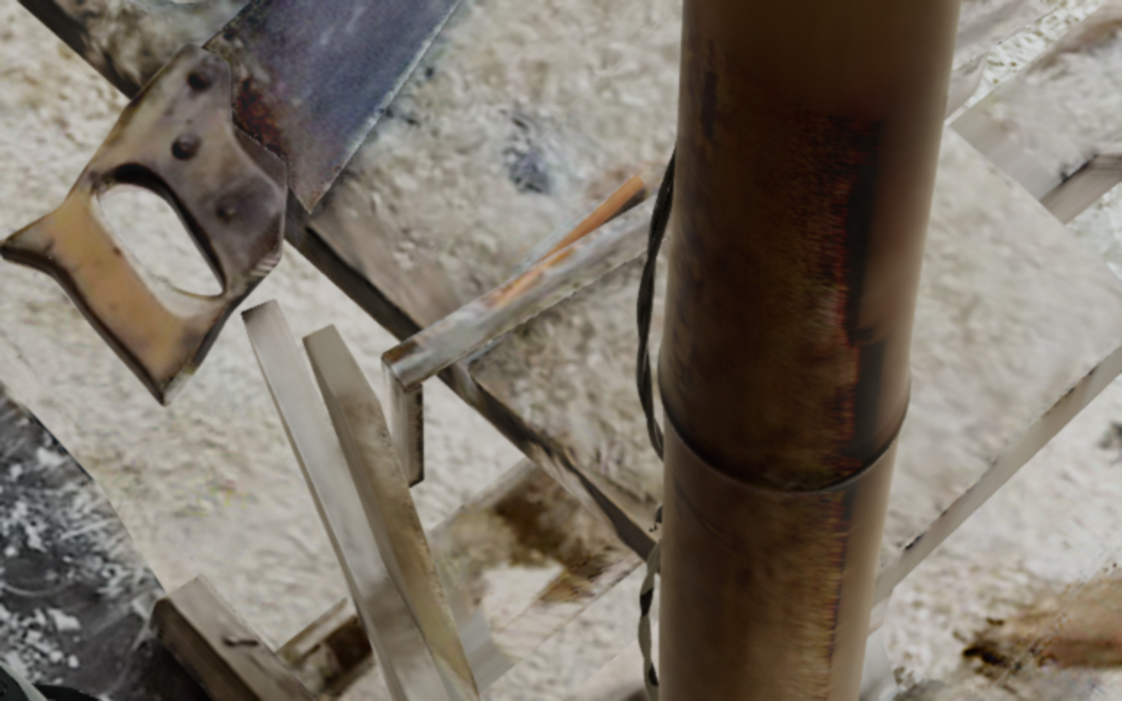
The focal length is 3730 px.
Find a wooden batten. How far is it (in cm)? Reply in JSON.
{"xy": [215, 662], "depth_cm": 164.0}
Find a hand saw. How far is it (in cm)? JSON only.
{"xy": [230, 186], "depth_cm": 175.0}
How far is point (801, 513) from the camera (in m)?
1.264
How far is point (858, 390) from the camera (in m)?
1.201
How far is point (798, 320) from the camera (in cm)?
115.1
